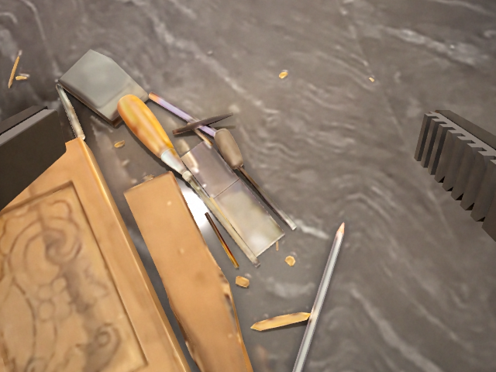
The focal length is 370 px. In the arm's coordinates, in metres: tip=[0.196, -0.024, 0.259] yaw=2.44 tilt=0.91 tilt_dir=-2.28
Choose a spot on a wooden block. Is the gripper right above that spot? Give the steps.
Wooden block: pixel (212, 301)
Going straight down, the gripper lands at: (241, 294)
Error right in the picture ≈ -0.026 m
Error up in the picture ≈ -0.009 m
Picture right, in the arm's axes = (cos(yaw), sin(yaw)) = (cos(2.44), sin(2.44)) = (-0.764, 0.645)
Picture up, in the arm's axes = (-sin(yaw), cos(yaw)) = (-0.645, -0.764)
Move = error right × picture right + error up × picture up = -0.026 × (-0.764, 0.645) + (-0.009) × (-0.645, -0.764) = (0.026, -0.010) m
Goal = tip + move = (0.196, -0.024) + (0.026, -0.010) = (0.222, -0.034) m
Length of the move = √(0.026² + (-0.010)²) = 0.028 m
Lined up (within 0.02 m)? 0.028 ≥ 0.02, so no
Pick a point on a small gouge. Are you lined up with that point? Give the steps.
Small gouge: pixel (229, 155)
Going straight down, the gripper lands at: (241, 294)
Error right in the picture ≈ -0.014 m
Error up in the picture ≈ 0.147 m
Picture right, in the arm's axes = (cos(yaw), sin(yaw)) = (cos(2.44), sin(2.44)) = (-0.764, 0.645)
Picture up, in the arm's axes = (-sin(yaw), cos(yaw)) = (-0.645, -0.764)
Move = error right × picture right + error up × picture up = -0.014 × (-0.764, 0.645) + 0.147 × (-0.645, -0.764) = (-0.084, -0.121) m
Goal = tip + move = (0.196, -0.024) + (-0.084, -0.121) = (0.112, -0.145) m
Length of the move = √((-0.084)² + (-0.121)²) = 0.147 m
Lined up (within 0.02 m)? 0.147 ≥ 0.02, so no
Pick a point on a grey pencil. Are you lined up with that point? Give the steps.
Grey pencil: pixel (311, 327)
Going straight down, the gripper lands at: (241, 294)
Error right in the picture ≈ 0.068 m
Error up in the picture ≈ -0.031 m
Picture right, in the arm's axes = (cos(yaw), sin(yaw)) = (cos(2.44), sin(2.44)) = (-0.764, 0.645)
Picture up, in the arm's axes = (-sin(yaw), cos(yaw)) = (-0.645, -0.764)
Move = error right × picture right + error up × picture up = 0.068 × (-0.764, 0.645) + (-0.031) × (-0.645, -0.764) = (-0.032, 0.068) m
Goal = tip + move = (0.196, -0.024) + (-0.032, 0.068) = (0.164, 0.044) m
Length of the move = √((-0.032)² + 0.068²) = 0.075 m
Lined up (within 0.02 m)? 0.075 ≥ 0.02, so no
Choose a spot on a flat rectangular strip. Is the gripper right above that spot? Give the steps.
Flat rectangular strip: pixel (260, 234)
Going straight down, the gripper lands at: (241, 294)
Error right in the picture ≈ 0.020 m
Error up in the picture ≈ 0.061 m
Picture right, in the arm's axes = (cos(yaw), sin(yaw)) = (cos(2.44), sin(2.44)) = (-0.764, 0.645)
Picture up, in the arm's axes = (-sin(yaw), cos(yaw)) = (-0.645, -0.764)
Move = error right × picture right + error up × picture up = 0.020 × (-0.764, 0.645) + 0.061 × (-0.645, -0.764) = (-0.055, -0.034) m
Goal = tip + move = (0.196, -0.024) + (-0.055, -0.034) = (0.141, -0.058) m
Length of the move = √((-0.055)² + (-0.034)²) = 0.065 m
Lined up (within 0.02 m)? 0.065 ≥ 0.02, so no
